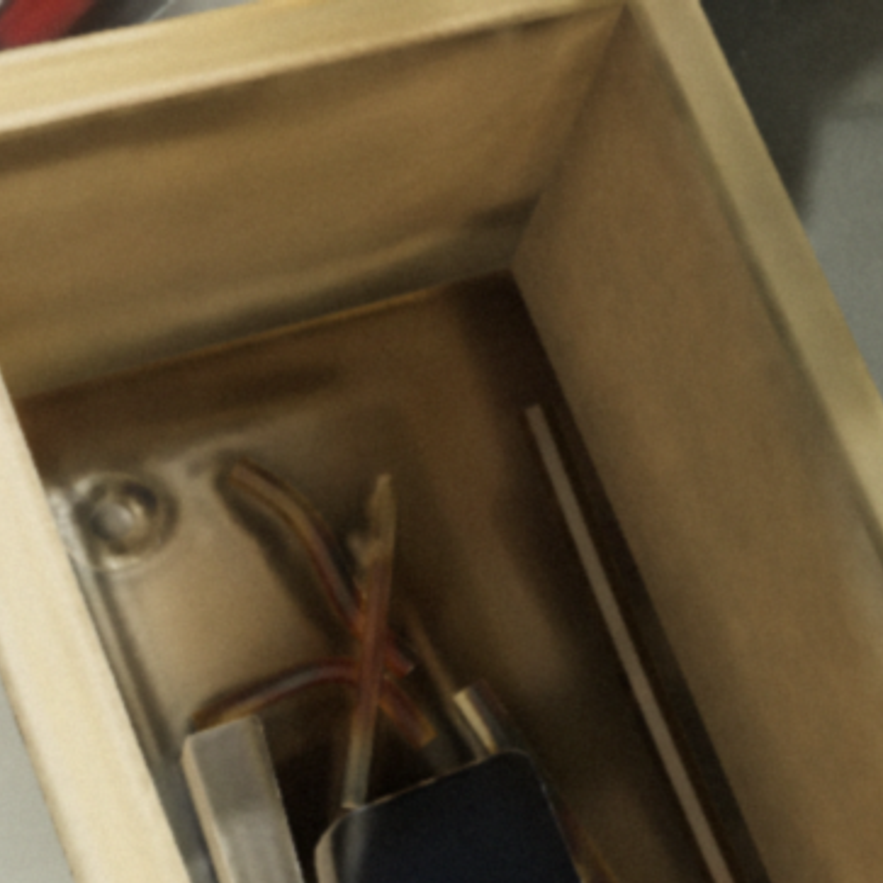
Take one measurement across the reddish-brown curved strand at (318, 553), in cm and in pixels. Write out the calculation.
Actual size ≈ 3.1 cm
Opposite edges: (240, 457), (364, 609)
Apparent size = √((364 - 240)² + (609 - 457)²) = 196 px
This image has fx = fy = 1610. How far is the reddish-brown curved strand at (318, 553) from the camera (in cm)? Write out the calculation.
Distance = focal length × actual size / apparent size = 1610 × 3.1 / 196 = 25.5 cm
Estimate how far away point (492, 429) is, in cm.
27.6
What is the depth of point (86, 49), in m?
0.189
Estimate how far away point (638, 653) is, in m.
0.266
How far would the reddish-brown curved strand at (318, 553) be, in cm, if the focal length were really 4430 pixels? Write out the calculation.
Distance = focal length × actual size / apparent size = 4430 × 3.1 / 196 = 70.1 cm
